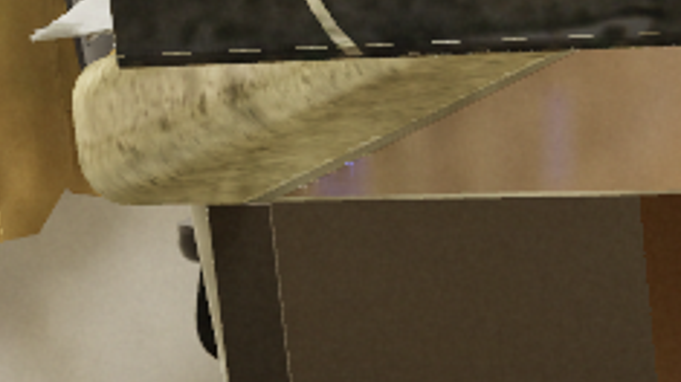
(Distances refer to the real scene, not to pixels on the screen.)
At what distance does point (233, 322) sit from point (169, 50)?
2.76 inches

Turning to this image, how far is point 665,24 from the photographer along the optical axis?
742 millimetres

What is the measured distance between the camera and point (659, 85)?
3.436 ft

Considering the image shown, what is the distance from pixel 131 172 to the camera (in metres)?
0.833

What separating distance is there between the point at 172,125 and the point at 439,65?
5.75 inches

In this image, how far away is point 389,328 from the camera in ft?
2.591

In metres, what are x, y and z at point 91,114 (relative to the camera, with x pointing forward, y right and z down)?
(0.821, -0.063, -0.020)

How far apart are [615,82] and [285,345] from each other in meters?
0.242

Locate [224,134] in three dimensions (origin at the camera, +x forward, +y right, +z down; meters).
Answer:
(0.877, -0.031, -0.015)

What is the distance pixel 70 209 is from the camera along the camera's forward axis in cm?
297.5

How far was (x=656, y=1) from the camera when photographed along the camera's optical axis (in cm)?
74.2

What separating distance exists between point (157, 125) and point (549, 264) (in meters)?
0.133

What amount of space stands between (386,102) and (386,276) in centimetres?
14.5

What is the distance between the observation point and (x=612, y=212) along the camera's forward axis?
2.487 feet

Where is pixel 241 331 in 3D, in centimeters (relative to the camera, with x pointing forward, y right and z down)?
(80.8, -2.5, 3.5)

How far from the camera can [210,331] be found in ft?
8.051

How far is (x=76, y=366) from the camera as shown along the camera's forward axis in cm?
298.0
